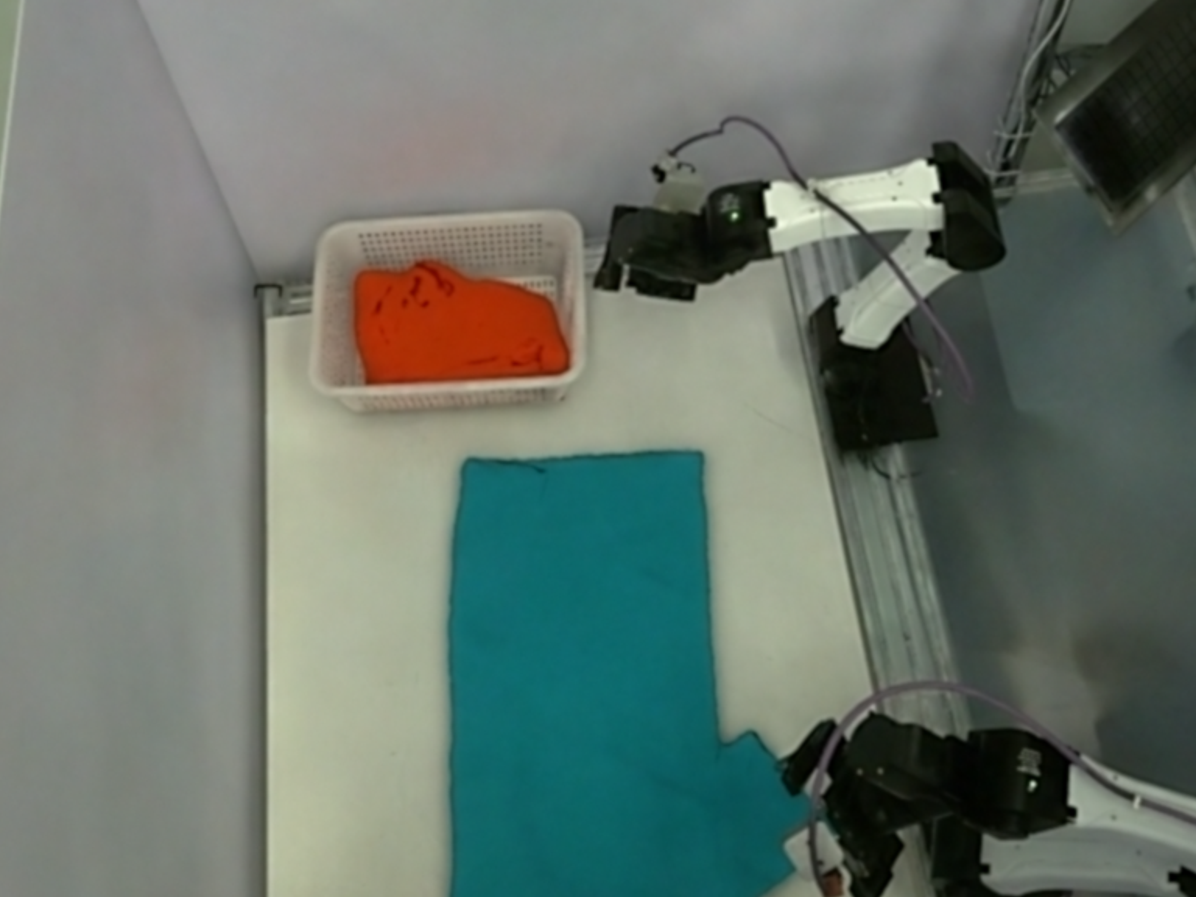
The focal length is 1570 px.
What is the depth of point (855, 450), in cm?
193.9
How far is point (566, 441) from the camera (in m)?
1.998
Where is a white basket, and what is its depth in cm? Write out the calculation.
Position in the image: (570, 263)
Edges: (311, 317), (585, 304)
Size in the image = √((585 − 311)² + (317 − 304)²) = 274 px
Real size ≈ 34.9 cm
Depth = focal length × real size / size in the image = 1570 × 34.9 / 274 = 200.0 cm
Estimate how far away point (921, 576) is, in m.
1.872
